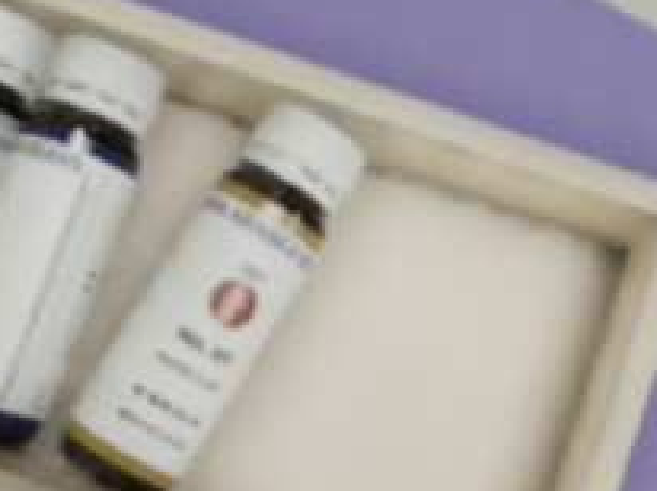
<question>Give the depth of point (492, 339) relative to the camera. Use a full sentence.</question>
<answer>Looking through the camera, point (492, 339) is about 21.3 cm away.</answer>
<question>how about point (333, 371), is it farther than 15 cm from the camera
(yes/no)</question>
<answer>yes</answer>
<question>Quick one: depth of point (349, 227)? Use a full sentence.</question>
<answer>The distance from the camera to point (349, 227) is 21.9 cm.</answer>
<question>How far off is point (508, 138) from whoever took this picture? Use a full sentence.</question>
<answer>Measured from the camera, point (508, 138) is 19.6 cm away.</answer>
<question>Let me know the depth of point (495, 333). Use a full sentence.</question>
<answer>Point (495, 333) is at a depth of 21.4 cm.</answer>
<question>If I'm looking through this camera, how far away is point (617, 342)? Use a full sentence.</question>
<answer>The image puts point (617, 342) at a depth of 19.5 cm.</answer>
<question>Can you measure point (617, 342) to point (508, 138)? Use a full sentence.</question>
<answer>The vector from point (617, 342) to point (508, 138) has a length of 4.3 cm.</answer>
